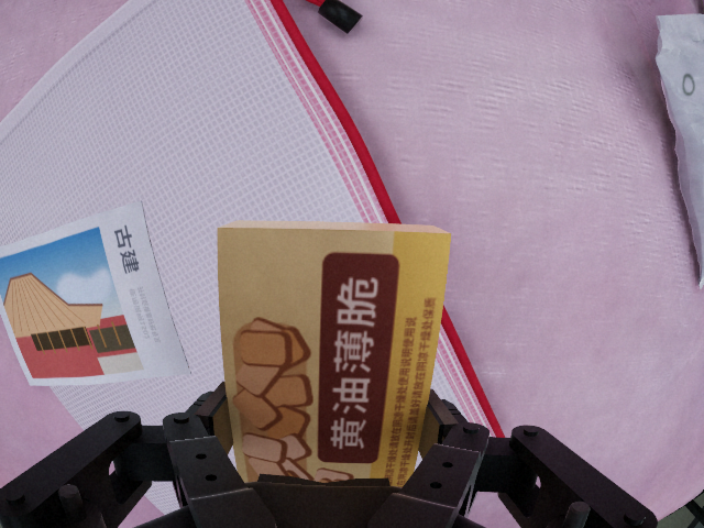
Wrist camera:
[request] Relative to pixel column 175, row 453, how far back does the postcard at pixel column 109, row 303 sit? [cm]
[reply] 8.9 centimetres
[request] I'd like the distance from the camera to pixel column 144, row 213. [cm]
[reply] 14.7 centimetres
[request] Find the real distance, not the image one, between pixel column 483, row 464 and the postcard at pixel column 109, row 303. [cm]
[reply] 18.2 centimetres
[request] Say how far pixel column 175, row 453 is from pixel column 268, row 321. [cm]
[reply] 5.3 centimetres
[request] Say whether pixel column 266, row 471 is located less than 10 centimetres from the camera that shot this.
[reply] No
